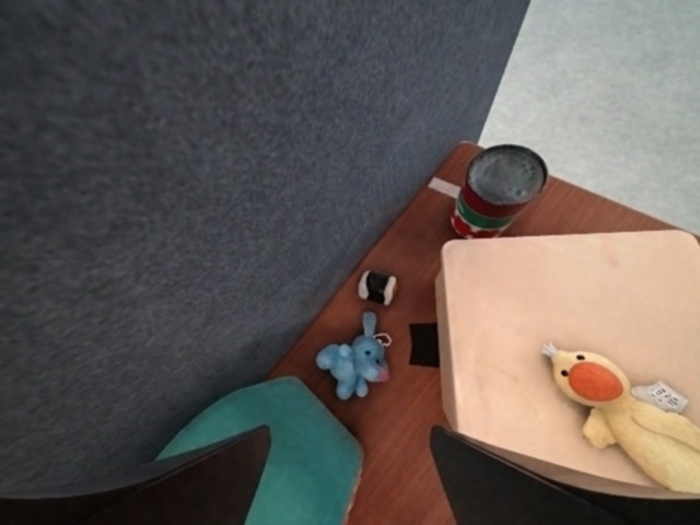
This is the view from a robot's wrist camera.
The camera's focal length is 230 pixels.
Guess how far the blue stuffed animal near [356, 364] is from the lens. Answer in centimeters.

~22.6 cm

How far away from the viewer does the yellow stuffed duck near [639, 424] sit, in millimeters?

~107 mm

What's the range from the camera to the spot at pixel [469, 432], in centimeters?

~13.9 cm

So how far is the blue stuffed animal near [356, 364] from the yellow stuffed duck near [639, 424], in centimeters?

~17.7 cm

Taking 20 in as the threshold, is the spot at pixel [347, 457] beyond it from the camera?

no

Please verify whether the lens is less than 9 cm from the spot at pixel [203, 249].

no

